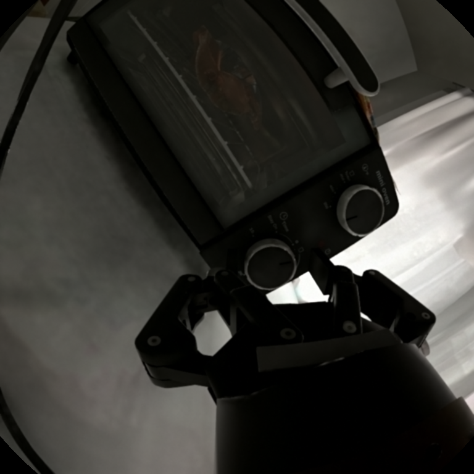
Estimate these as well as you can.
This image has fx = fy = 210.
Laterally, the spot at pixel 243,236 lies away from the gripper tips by 0.024 meters left.
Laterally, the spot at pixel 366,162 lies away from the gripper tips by 0.081 meters right.
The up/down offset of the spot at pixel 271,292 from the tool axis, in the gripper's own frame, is 0.156 meters down.
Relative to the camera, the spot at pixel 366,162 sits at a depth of 0.150 meters.
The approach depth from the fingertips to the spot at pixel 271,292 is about 0.170 meters.
